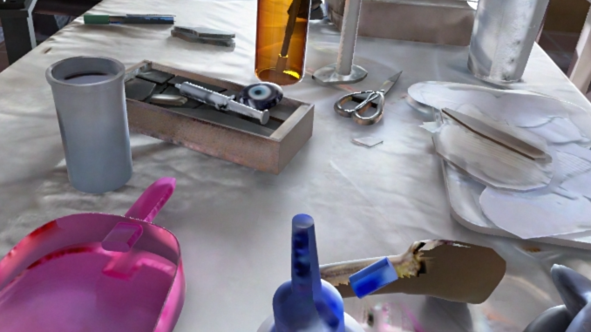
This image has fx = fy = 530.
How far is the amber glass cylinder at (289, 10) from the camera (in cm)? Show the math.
Physical span: about 6.7 cm
Endpoints: (257, 7), (310, 12)
Span in the image = sqrt((310 - 257)^2 + (12 - 7)^2) = 53 px
Distance from the camera = focal length * physical span / span in the image = 530 * 6.7 / 53 = 67.0 cm
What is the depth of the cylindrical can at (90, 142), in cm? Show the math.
Physical span: about 12.2 cm
Endpoints: (84, 55), (94, 193)
Span in the image = sqrt((94 - 84)^2 + (193 - 55)^2) = 138 px
Distance from the camera = focal length * physical span / span in the image = 530 * 12.2 / 138 = 46.9 cm
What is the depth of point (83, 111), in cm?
43.5
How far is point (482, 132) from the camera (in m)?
0.591
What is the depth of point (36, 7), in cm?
126.6
